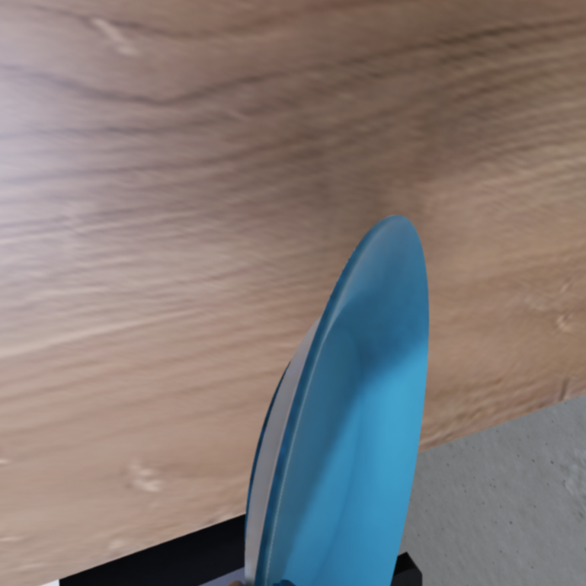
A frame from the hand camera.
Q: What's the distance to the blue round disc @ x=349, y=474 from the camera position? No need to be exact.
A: 14 cm
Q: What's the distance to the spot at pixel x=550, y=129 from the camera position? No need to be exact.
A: 24 cm
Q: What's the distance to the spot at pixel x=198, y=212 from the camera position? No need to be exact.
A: 19 cm
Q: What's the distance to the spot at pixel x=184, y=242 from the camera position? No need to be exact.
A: 20 cm
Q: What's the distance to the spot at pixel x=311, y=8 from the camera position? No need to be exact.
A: 18 cm
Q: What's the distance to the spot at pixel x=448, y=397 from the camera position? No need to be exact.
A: 28 cm
